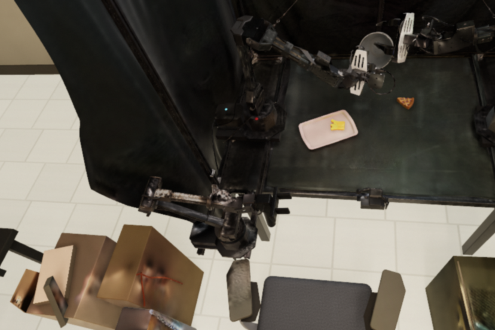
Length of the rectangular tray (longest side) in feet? 0.7 feet
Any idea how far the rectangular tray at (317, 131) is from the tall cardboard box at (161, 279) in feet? 3.1 feet
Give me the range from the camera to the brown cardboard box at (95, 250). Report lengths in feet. 4.4 feet
